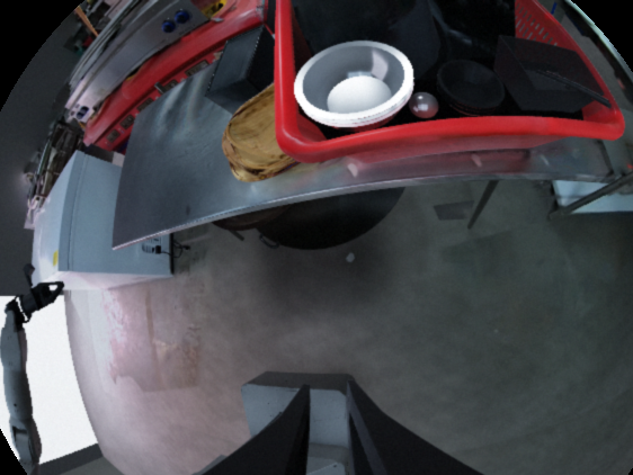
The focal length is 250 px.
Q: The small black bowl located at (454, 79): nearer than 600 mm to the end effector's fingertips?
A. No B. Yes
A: B
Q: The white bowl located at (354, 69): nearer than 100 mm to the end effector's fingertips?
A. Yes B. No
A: B
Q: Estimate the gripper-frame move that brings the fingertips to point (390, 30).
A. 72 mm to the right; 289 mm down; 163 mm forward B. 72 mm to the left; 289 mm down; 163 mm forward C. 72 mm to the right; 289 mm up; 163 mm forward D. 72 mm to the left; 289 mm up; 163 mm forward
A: C
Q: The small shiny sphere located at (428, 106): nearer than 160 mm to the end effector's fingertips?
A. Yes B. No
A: B
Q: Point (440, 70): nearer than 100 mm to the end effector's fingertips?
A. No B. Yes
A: A
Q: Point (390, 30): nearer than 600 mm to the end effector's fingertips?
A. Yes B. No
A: A
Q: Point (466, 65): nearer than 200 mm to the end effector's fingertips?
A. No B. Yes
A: A
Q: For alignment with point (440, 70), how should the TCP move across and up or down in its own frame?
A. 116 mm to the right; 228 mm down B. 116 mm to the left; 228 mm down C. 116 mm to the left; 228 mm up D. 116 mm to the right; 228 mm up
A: D
